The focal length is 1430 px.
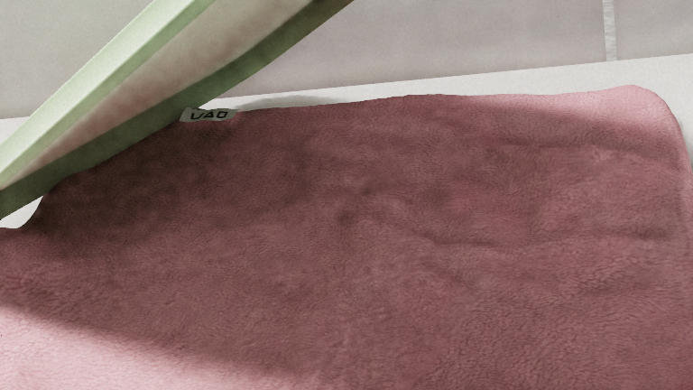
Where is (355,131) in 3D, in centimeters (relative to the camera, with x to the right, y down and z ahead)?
(0.5, -3.5, 77.7)

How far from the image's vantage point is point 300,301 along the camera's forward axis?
62.8cm

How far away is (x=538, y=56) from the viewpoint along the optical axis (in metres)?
0.864

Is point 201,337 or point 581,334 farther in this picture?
point 201,337

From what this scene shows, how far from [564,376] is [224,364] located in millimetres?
141

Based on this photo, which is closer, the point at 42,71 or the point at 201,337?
the point at 201,337

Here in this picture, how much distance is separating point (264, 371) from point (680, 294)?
174 mm

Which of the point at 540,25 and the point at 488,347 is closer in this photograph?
the point at 488,347

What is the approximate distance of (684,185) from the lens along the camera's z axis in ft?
2.196

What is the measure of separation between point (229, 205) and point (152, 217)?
4.0 centimetres

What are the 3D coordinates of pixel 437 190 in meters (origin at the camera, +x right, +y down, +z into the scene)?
(0.045, -0.002, 0.704)

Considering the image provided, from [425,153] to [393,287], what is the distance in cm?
13.4

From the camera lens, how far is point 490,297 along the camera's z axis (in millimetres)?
611

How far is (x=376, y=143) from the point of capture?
2.499ft

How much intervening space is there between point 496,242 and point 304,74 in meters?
0.271

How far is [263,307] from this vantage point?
2.055 ft

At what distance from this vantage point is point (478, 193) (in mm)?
695

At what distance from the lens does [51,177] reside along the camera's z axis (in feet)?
2.528

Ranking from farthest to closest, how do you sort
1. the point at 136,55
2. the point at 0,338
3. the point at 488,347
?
1. the point at 0,338
2. the point at 488,347
3. the point at 136,55

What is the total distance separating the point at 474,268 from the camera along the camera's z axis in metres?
0.632

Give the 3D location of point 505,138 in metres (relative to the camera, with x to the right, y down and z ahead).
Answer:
(0.083, -0.029, 0.746)

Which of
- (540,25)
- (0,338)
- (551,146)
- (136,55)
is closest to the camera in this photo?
(136,55)

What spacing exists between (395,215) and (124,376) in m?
0.159
